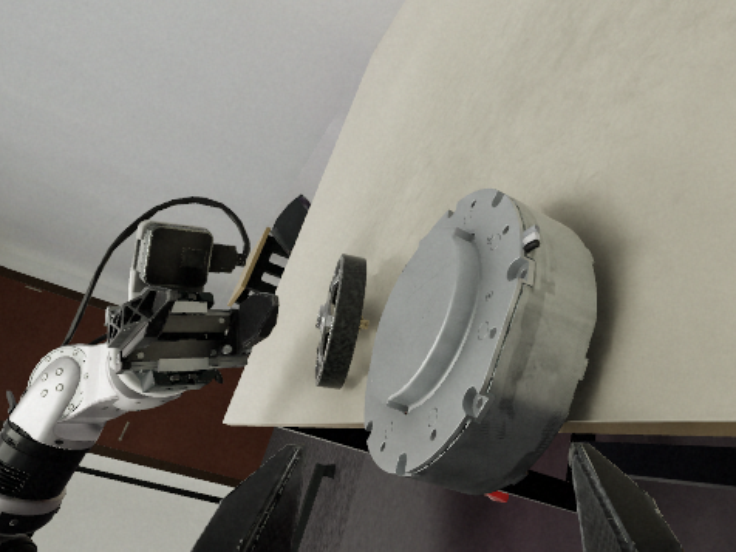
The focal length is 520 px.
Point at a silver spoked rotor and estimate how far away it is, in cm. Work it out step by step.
Position in the image: (331, 371)
Edge pixels: (329, 388), (355, 256)
Span in the image = sqrt((355 - 329)^2 + (388 - 256)^2) = 135 px
True span ≈ 8.1 cm
Depth = focal length * true span / span in the image = 520 * 8.1 / 135 = 31.2 cm
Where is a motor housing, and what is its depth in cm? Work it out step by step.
Position in the image: (481, 344)
Edge pixels: (426, 482), (537, 210)
Span in the image = sqrt((537 - 426)^2 + (482 - 210)^2) = 294 px
True span ≈ 8.2 cm
Depth = focal length * true span / span in the image = 520 * 8.2 / 294 = 14.5 cm
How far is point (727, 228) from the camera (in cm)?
12.4
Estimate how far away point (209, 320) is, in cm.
35.4
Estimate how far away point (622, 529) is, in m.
0.08
